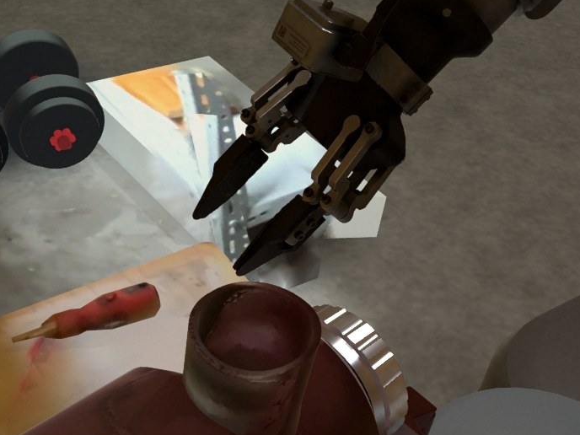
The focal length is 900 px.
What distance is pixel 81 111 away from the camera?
175.3 cm

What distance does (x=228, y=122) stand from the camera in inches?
73.61

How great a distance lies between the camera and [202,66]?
202.5 centimetres

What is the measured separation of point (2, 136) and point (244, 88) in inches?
21.06

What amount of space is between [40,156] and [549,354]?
3.443ft

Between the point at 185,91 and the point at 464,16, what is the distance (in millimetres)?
1492

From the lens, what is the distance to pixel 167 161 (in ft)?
5.727

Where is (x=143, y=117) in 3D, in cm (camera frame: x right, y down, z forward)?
(-30.1, -20.5, 184.7)

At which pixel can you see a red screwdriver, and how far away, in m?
(68, 324), 0.547 m

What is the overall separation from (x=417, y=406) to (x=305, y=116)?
18.9cm

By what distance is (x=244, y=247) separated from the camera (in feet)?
5.213

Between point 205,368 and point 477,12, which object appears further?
point 477,12

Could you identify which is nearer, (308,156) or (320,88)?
(320,88)

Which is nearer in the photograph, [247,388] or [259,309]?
[247,388]

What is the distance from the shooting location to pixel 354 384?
30.7cm

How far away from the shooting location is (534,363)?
1246mm

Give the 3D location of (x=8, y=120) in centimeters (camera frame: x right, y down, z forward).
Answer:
(-54.8, -18.8, 174.4)

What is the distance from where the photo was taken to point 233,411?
26.7 cm
